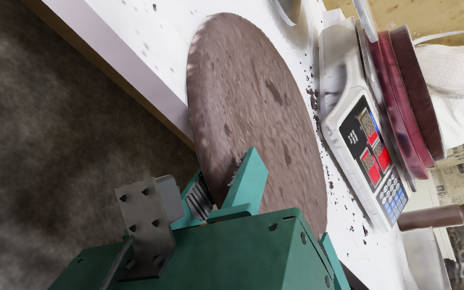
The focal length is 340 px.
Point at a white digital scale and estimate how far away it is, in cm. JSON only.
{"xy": [341, 90], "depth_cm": 55.9}
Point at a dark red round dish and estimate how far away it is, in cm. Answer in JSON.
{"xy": [410, 138], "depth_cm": 58.3}
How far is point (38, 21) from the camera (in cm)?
110.7
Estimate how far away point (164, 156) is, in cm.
145.3
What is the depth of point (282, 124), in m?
0.374
